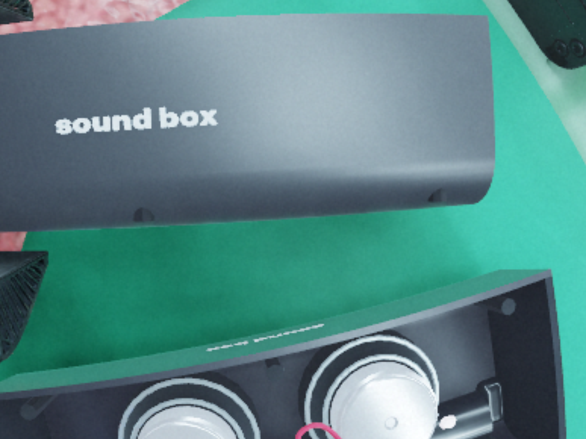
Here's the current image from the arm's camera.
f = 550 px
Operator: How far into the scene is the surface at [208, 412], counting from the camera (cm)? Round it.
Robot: 21
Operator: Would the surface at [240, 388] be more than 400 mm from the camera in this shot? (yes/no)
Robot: No
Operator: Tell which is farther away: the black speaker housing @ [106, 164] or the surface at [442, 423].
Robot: surface at [442, 423]
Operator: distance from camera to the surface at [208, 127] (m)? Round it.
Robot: 0.15
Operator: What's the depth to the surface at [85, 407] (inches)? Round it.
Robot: 9
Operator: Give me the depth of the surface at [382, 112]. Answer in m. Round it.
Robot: 0.16
